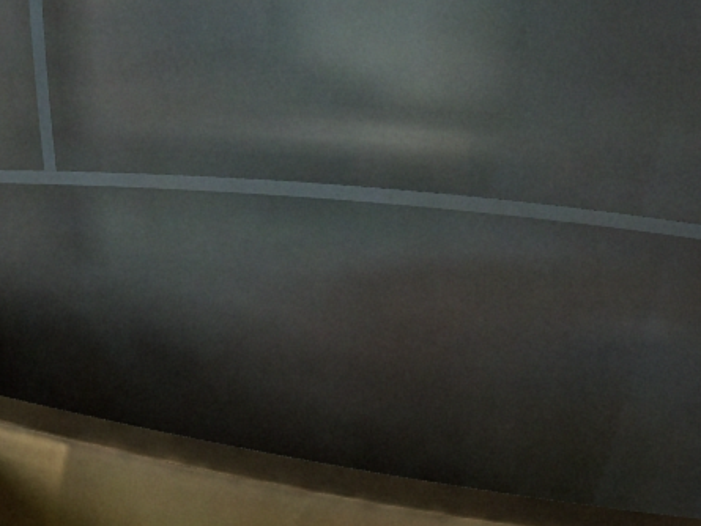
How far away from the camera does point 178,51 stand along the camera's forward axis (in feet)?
0.42

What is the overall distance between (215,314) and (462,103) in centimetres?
6.8

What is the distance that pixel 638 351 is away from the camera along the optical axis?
0.469ft

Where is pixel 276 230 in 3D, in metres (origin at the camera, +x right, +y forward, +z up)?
(-0.015, 0.141, 0.006)

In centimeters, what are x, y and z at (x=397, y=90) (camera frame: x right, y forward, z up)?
(0.9, 12.8, 3.2)

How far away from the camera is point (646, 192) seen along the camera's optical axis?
130 millimetres

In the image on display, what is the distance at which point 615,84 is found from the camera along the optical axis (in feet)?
0.40

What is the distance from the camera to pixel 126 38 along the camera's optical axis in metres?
0.13

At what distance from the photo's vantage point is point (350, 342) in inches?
5.90

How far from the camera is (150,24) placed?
0.417ft

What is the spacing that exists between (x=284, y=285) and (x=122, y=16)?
2.50 inches

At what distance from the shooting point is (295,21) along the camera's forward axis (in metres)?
0.12

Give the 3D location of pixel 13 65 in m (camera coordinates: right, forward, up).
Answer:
(-0.069, 0.132, 0.042)

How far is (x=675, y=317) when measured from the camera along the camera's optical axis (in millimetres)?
139
